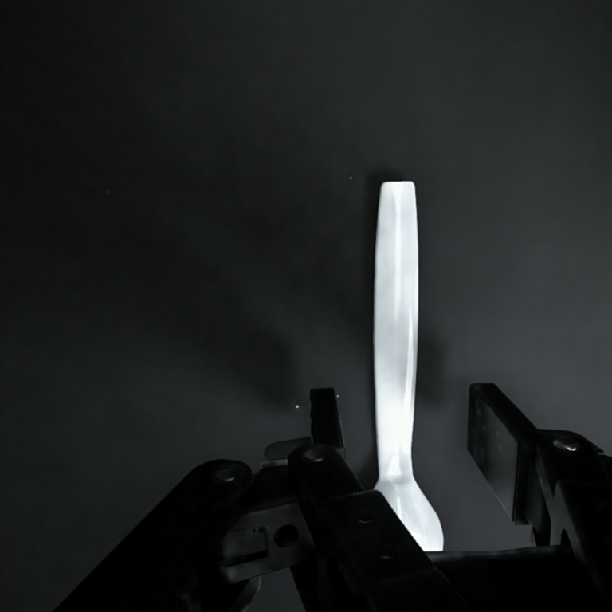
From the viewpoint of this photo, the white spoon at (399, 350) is 17 centimetres away.
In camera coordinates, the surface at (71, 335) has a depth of 17 centimetres.
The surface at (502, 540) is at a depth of 19 centimetres.
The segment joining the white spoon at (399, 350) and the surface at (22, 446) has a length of 12 centimetres.
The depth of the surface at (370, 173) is 16 centimetres.
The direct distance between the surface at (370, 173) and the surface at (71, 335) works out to 10 centimetres.
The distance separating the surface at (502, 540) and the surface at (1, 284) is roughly 18 centimetres.
